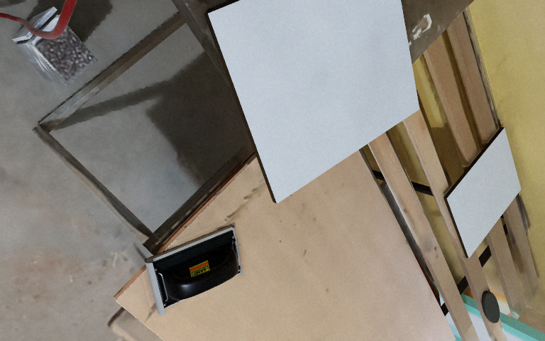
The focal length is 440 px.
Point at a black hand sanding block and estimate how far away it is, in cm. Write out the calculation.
Location: (169, 278)
Edges: (151, 287), (239, 253)
Size in pixels = √((239 − 151)² + (287 − 253)²) = 94 px
Physical size ≈ 17.2 cm
Distance = focal length × physical size ÷ size in pixels = 440 × 17.2 ÷ 94 = 80.5 cm
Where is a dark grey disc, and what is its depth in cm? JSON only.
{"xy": [492, 312], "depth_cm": 150.1}
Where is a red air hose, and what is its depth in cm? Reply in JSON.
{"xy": [63, 20], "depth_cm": 51.2}
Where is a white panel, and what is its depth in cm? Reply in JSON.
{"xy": [472, 213], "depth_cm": 130.5}
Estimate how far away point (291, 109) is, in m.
0.570
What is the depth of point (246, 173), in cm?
84.7
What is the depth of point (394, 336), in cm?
123.8
